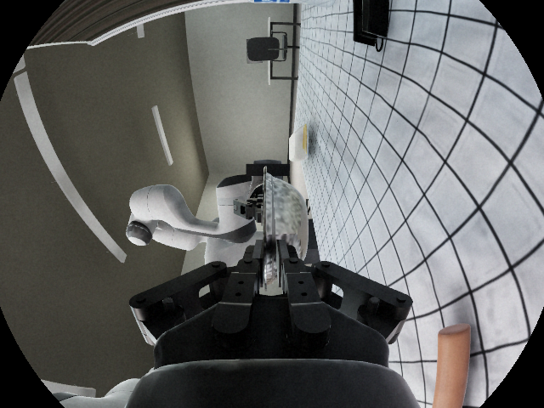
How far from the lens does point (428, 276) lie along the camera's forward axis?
13.0 centimetres

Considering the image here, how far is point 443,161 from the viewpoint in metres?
0.116

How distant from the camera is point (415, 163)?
15.4 cm

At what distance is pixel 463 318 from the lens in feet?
0.262

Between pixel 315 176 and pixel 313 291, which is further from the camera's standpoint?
pixel 315 176

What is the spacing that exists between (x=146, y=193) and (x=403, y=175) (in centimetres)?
61.3

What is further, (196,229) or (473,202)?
(196,229)

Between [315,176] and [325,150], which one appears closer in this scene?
[325,150]

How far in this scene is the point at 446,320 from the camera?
0.097 meters

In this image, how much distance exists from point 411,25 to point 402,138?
12.4cm

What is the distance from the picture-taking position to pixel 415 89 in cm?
13.3

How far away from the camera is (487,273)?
6.9 cm

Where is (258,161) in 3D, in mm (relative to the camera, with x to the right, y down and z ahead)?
(-29, -94, 430)

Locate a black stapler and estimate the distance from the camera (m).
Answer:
(378, 11), 0.124 m

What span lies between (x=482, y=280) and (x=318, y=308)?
0.409 feet

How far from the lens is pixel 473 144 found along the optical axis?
0.272 ft

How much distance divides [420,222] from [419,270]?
0.150 feet

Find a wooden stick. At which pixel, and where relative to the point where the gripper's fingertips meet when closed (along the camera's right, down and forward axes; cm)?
[455, 336], offset (11.8, 4.6, -8.3)

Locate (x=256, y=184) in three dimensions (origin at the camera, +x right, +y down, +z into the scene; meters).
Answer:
(-0.034, -0.042, 0.436)
